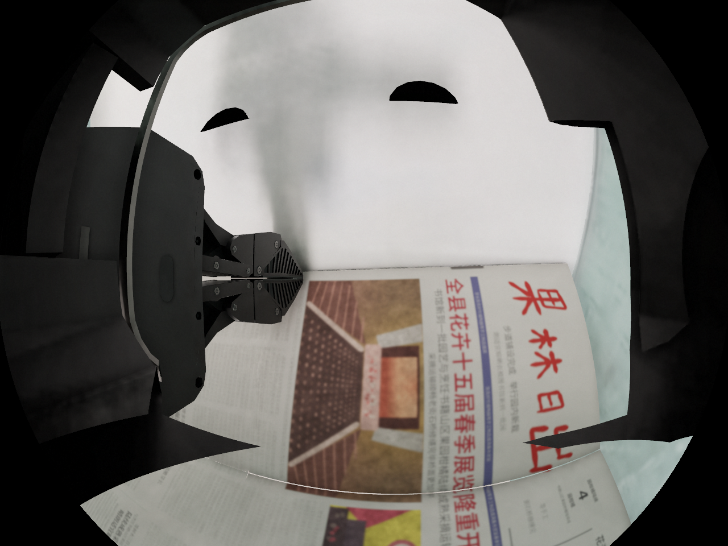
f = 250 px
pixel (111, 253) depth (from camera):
37 mm.
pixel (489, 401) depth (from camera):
141 mm.
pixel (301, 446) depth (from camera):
141 mm.
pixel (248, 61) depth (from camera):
137 mm.
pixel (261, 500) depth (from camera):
111 mm.
